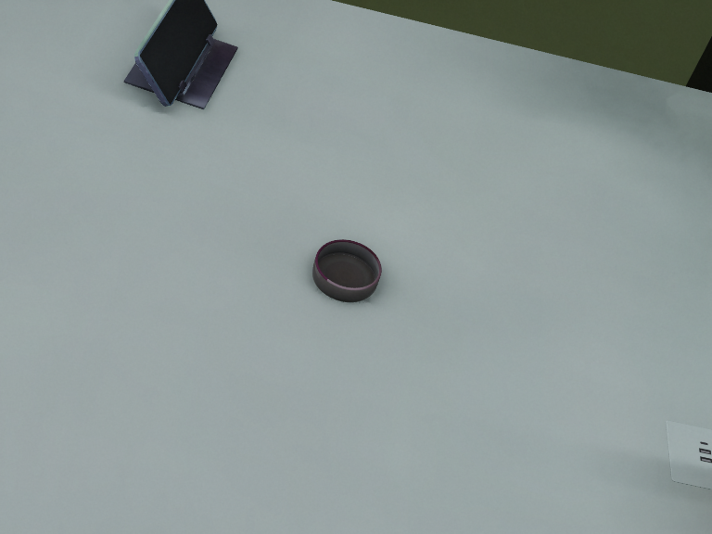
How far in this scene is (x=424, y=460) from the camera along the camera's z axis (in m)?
1.147

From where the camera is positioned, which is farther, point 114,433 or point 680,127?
point 680,127

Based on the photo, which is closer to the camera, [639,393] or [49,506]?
[49,506]

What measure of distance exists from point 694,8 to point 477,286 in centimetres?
216.7

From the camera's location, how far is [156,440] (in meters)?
1.098

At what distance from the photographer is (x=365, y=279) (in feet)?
4.200

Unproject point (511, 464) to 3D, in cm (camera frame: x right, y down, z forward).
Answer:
(14.3, 18.2, 116.6)

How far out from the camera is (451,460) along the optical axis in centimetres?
115.3

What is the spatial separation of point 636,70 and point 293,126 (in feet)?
5.755

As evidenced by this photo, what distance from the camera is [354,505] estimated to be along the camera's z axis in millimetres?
1097

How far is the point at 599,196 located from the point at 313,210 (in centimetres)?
34.7

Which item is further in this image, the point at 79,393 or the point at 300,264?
the point at 300,264

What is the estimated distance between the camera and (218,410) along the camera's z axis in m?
1.134

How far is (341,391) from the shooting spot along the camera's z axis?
3.869 feet

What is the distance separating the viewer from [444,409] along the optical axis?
1.192 metres

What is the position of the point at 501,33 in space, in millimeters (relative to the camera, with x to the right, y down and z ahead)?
(341, -548, 2964)

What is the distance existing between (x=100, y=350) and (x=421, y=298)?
330mm
